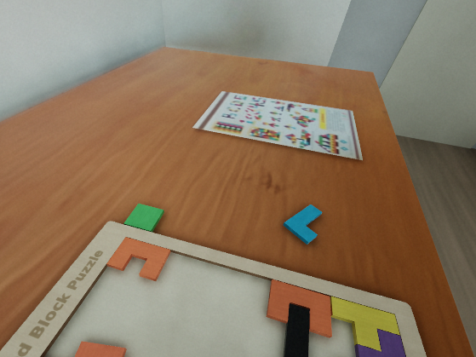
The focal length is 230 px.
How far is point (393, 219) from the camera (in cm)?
24.3
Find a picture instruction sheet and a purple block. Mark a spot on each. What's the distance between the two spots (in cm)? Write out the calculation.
Picture instruction sheet: at (319, 125), depth ~ 37.6 cm
Purple block: at (389, 344), depth ~ 15.3 cm
Difference in the image plane ~ 24.1 cm
Depth difference = 37.6 - 15.3 = 22.3 cm
Distance = sqrt(difference in the image plane**2 + depth difference**2) = sqrt(24.1**2 + 22.3**2) = 32.8 cm
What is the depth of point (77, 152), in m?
0.313
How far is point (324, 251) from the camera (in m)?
0.213
